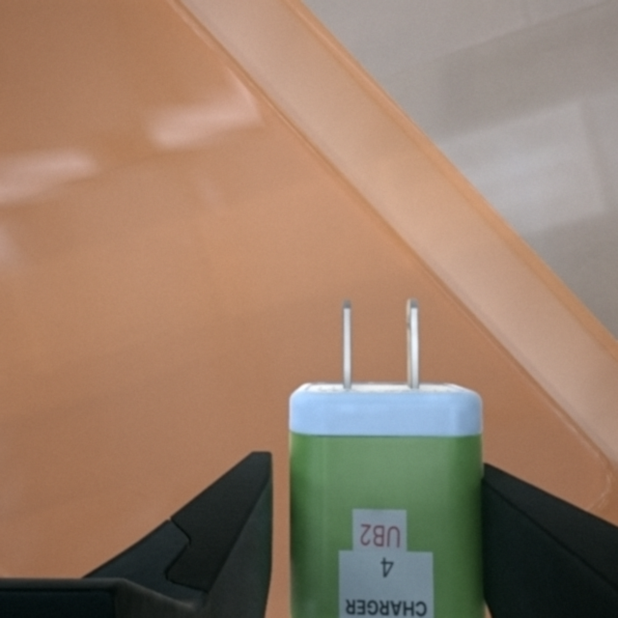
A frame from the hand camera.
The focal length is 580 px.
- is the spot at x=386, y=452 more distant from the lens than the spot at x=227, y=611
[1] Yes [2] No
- 1
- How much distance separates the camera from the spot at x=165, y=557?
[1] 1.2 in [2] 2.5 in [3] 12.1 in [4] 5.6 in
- 2
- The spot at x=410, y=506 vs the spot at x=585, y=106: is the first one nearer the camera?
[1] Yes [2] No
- 1
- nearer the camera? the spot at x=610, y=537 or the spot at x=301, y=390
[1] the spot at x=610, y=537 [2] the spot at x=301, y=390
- 1
